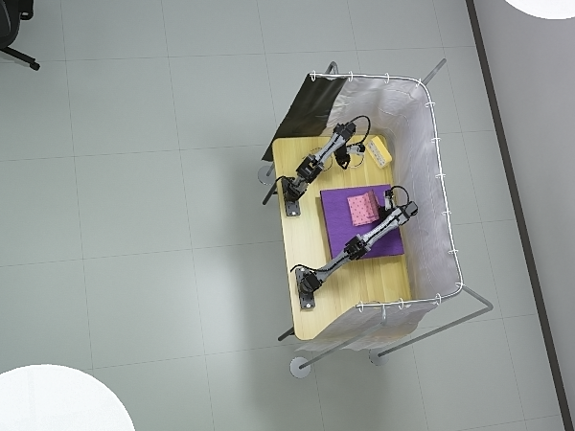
How far is the short trousers near (360, 204) away from the yellow alarm clock near (376, 153) in metres? Answer in a sentence.
Answer:
The short trousers near (360, 204) and the yellow alarm clock near (376, 153) sit about 0.33 metres from each other.
depth from camera for the yellow alarm clock near (376, 153)
Measure in metres. Answer in a sentence.
Answer:
The picture puts the yellow alarm clock near (376, 153) at a depth of 4.28 metres.
Any idea how far the surface at (567, 421) is from the surface at (322, 163) in metres? Answer in a sentence.
Answer:
Taking depth into account, the surface at (567, 421) and the surface at (322, 163) are 2.35 metres apart.
What distance separates the short trousers near (360, 204) from the camera in metres? Answer in a sentence.
Answer:
The scene depth at the short trousers near (360, 204) is 4.10 metres.
